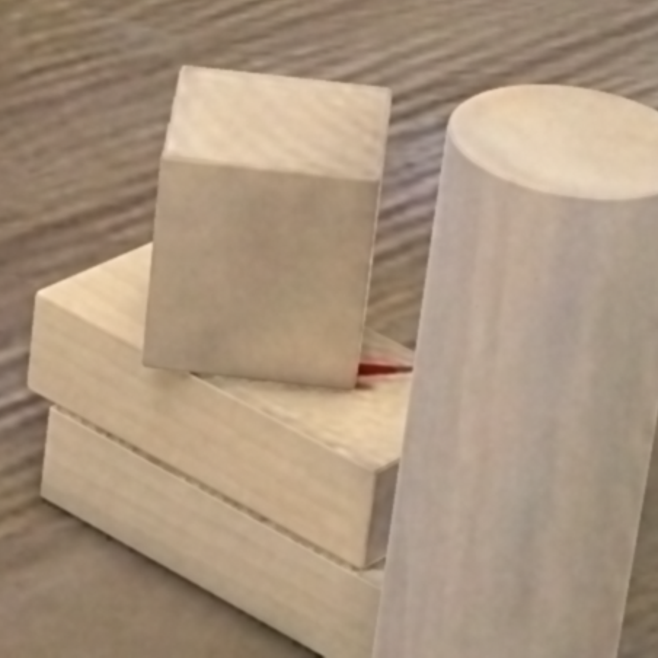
The wooden cube near (x=220, y=252) width, in cm? Roughly is fine. Reply in plain English.
Edge to edge, the wooden cube near (x=220, y=252) spans 3 cm.
The wooden cube near (x=220, y=252) — real length, in cm? Roughly is fine. Reply in plain English.
Measured end to end, the wooden cube near (x=220, y=252) is approximately 4 cm.
I'd like the distance from the camera to the flat wooden block near (x=232, y=558). In cm, please. Roughly is fine. Reply in plain English.
The distance between the lens and the flat wooden block near (x=232, y=558) is 58 cm.
